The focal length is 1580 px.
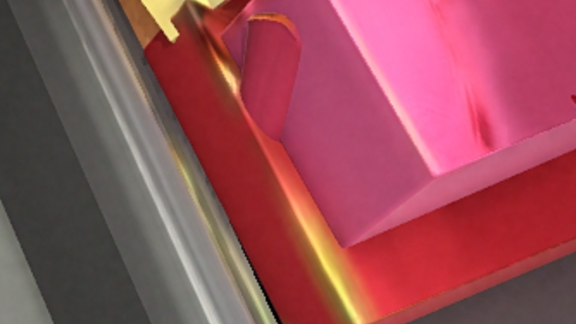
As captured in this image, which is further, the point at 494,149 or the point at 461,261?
the point at 461,261

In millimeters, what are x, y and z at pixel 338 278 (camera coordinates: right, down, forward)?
(16, 37, 503)

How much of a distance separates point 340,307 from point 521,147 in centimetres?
7.7

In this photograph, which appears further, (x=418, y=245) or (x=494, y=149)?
(x=418, y=245)

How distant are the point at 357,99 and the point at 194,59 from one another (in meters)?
0.071

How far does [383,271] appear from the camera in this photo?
513 mm

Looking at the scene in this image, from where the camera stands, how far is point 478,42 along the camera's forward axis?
19.87 inches

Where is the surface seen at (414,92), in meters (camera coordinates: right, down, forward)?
(0.038, -0.021, 0.480)

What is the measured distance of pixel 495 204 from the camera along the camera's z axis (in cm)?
55.3

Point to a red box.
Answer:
[454,262]

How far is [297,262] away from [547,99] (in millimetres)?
96

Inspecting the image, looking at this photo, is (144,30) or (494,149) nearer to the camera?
(494,149)

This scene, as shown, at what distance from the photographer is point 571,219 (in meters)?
0.569

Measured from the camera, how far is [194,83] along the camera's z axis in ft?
1.742

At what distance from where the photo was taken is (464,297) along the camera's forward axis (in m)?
0.568

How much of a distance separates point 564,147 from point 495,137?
3.26 inches

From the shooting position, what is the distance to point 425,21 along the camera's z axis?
497 mm

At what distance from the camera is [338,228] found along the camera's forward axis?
0.506m
